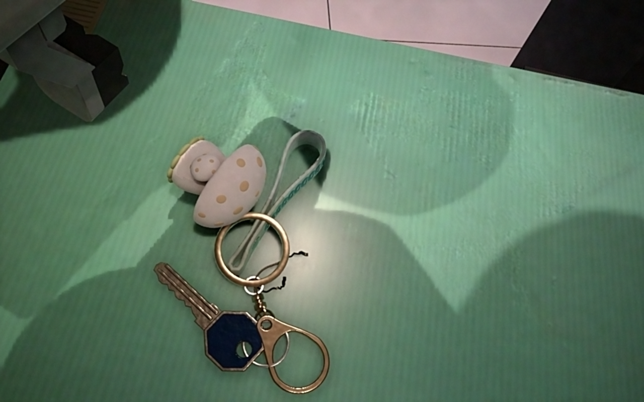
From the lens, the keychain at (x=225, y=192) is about 8.7 in away.
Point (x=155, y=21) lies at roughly 11.7 in from the camera.
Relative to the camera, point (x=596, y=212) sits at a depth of 10.8 in.
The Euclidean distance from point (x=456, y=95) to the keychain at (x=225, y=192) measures 5.6 in.
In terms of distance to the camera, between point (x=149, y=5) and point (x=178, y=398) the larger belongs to point (x=149, y=5).
